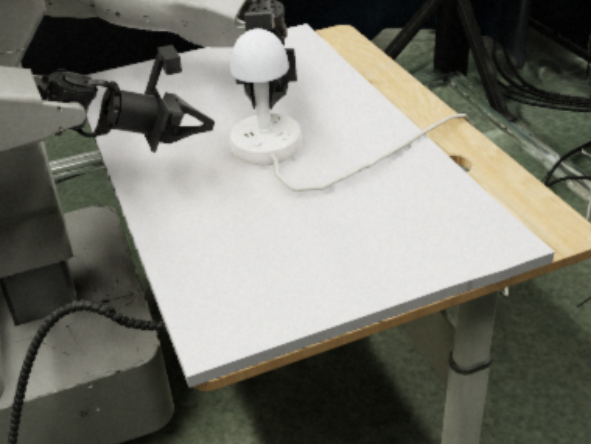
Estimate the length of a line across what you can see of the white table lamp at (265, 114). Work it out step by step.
Real size ≈ 20.9 cm
Opposite edges: (265, 29), (265, 165)
Size in the image = 165 − 29 = 136 px
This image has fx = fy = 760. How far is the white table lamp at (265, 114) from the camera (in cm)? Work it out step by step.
Depth = focal length × real size ÷ size in the image = 760 × 20.9 ÷ 136 = 116.8 cm
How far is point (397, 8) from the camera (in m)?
2.560
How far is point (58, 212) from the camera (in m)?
1.314
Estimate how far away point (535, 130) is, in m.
2.284
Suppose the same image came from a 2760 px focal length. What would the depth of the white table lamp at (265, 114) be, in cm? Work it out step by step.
Depth = focal length × real size ÷ size in the image = 2760 × 20.9 ÷ 136 = 424.1 cm
